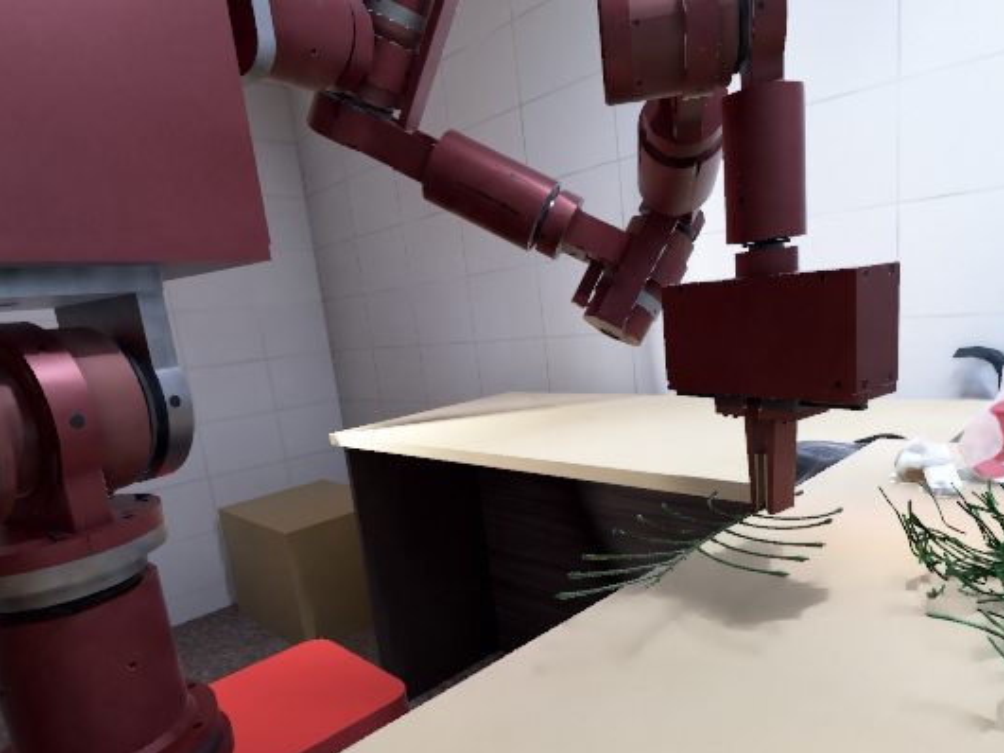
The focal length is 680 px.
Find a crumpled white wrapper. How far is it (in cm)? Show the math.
Pixel: (938, 464)
Edge pixels: (898, 454), (956, 472)
Size in pixels = √((956 − 898)² + (472 − 454)²) = 61 px
Physical size ≈ 5.6 cm
Distance = focal length × physical size ÷ size in pixels = 680 × 5.6 ÷ 61 = 62.4 cm
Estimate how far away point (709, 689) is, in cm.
33.3
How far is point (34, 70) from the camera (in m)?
0.341
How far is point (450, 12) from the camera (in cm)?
64.0
